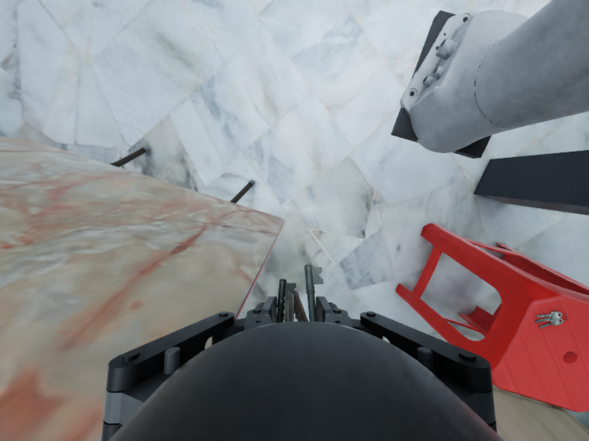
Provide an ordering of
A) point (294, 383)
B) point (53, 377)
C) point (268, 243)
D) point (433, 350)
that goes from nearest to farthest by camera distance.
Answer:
point (294, 383) < point (433, 350) < point (53, 377) < point (268, 243)

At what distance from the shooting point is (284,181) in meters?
0.89

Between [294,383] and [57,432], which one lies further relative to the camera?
[57,432]

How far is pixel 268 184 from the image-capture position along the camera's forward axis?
89.9cm

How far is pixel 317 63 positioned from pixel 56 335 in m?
0.97

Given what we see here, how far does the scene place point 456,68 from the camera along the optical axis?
0.29 meters

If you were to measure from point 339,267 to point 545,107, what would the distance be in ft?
2.68

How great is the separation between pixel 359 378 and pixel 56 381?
250 millimetres

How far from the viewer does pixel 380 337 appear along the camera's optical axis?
0.11 metres

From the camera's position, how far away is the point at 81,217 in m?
0.36

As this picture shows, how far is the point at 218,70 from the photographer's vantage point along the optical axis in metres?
0.82

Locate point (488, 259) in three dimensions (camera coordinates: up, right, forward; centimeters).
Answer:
(-11.1, 55.5, 59.1)

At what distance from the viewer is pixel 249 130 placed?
858 mm

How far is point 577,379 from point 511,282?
0.840ft

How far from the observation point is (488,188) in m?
0.77

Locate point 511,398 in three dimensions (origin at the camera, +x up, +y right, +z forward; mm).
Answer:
(-769, 937, 891)

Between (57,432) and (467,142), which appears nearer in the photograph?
(57,432)
